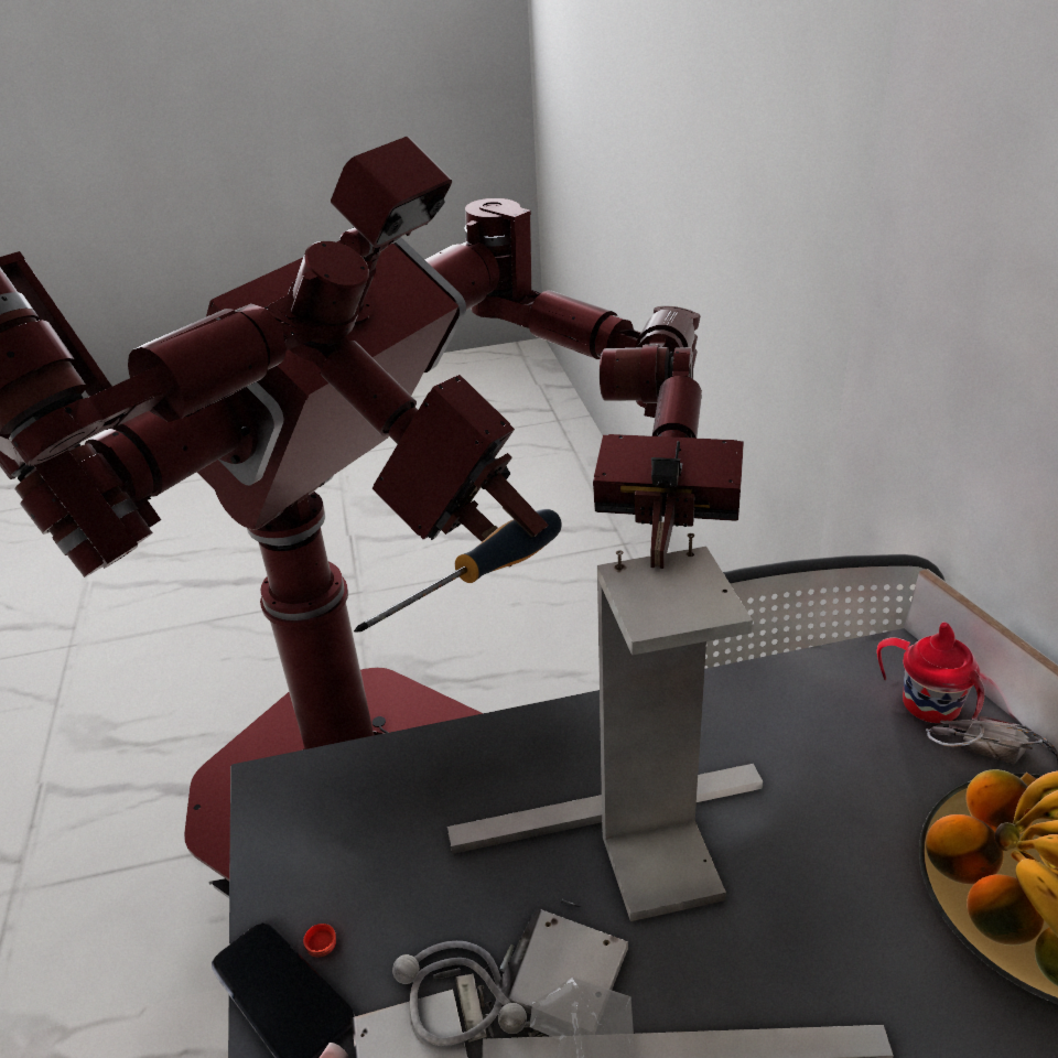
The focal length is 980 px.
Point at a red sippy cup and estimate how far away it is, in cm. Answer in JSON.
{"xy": [939, 705], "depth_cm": 124.0}
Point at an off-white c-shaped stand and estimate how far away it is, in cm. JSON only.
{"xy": [649, 637], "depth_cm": 83.7}
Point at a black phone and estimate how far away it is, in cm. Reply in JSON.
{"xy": [273, 980], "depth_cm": 102.7}
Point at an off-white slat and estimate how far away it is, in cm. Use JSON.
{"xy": [578, 811], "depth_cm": 117.2}
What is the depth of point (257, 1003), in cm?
100.8
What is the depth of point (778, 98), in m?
1.730
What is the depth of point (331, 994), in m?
1.010
